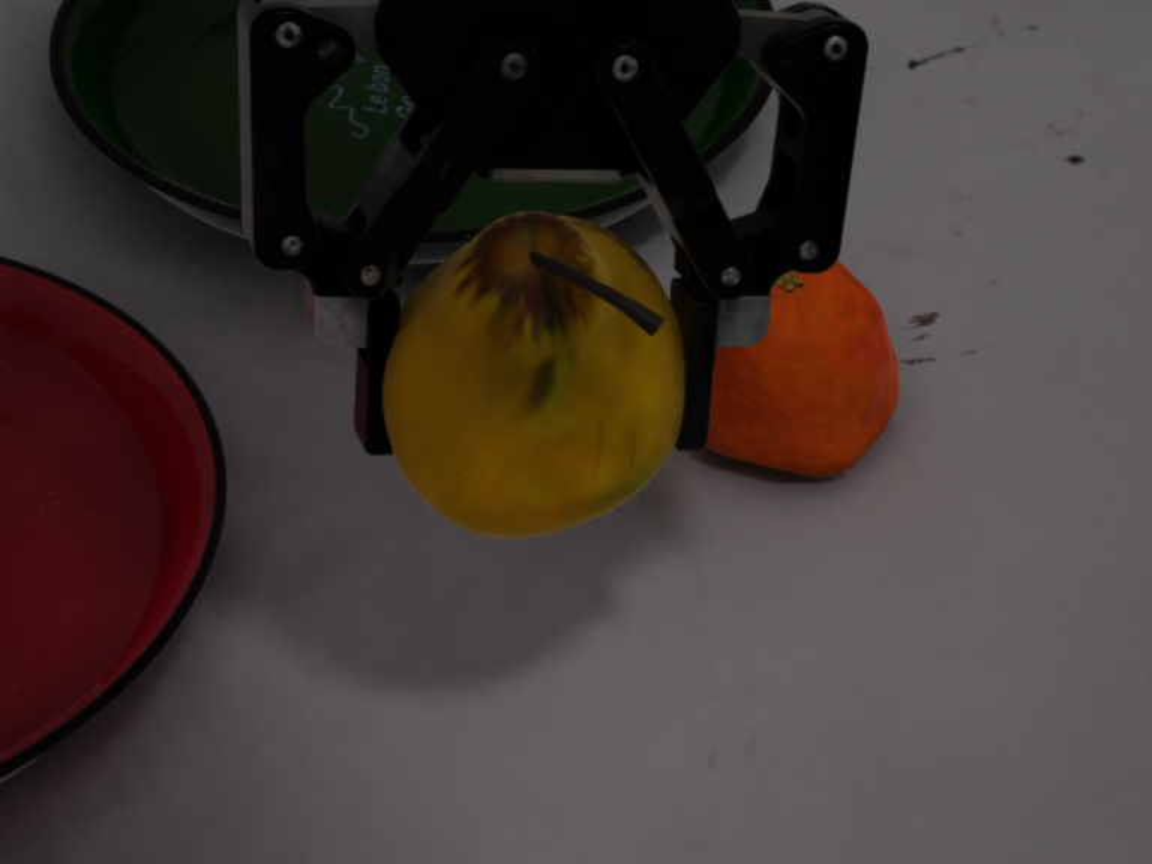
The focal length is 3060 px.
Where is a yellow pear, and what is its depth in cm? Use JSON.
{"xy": [534, 380], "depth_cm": 67.1}
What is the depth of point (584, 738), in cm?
74.5
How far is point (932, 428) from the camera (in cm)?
84.3
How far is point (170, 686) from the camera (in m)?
0.76
